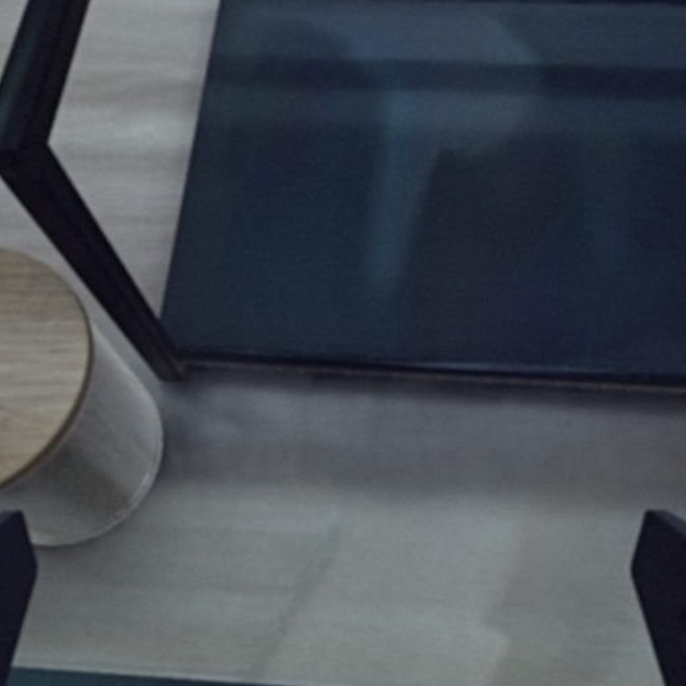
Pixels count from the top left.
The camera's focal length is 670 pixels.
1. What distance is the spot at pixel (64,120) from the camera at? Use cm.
29.7
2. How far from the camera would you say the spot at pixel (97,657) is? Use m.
0.211
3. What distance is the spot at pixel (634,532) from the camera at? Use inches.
9.0
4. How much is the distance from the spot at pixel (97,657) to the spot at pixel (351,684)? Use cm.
8.1
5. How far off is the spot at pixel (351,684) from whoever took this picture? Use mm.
210
